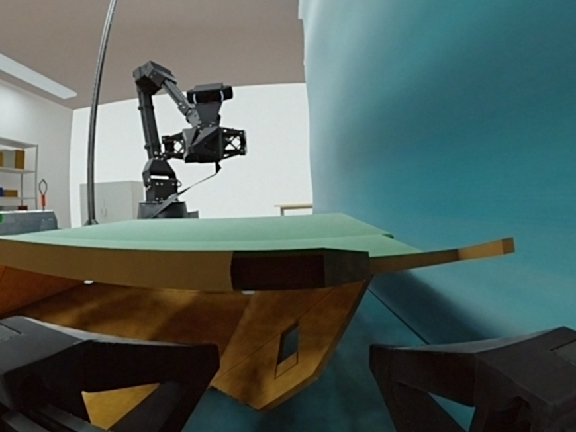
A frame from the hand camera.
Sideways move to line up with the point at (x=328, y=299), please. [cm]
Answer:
Right 1.5 centimetres
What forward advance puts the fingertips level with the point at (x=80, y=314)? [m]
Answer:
0.094 metres
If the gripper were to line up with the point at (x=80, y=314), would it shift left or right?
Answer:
Left
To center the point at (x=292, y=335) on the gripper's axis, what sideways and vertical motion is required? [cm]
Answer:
Left 0.4 centimetres; down 3.0 centimetres
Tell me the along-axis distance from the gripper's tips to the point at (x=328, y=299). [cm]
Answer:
1.8 centimetres
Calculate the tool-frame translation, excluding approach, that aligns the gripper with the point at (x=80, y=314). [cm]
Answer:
Left 19.2 centimetres; down 3.7 centimetres
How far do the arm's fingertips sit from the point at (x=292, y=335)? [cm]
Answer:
10.2 centimetres
